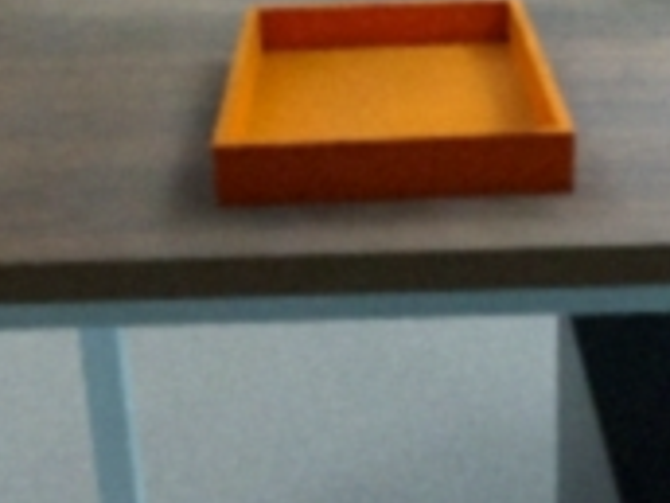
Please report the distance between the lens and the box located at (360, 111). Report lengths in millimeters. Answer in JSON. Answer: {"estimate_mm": 983}
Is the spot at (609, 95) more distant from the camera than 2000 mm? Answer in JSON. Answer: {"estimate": false}
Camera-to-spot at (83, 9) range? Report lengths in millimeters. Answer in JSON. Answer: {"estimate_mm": 1281}
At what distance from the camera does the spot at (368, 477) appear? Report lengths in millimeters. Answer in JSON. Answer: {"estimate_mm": 1918}
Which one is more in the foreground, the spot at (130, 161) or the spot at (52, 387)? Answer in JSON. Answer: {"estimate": "spot at (130, 161)"}
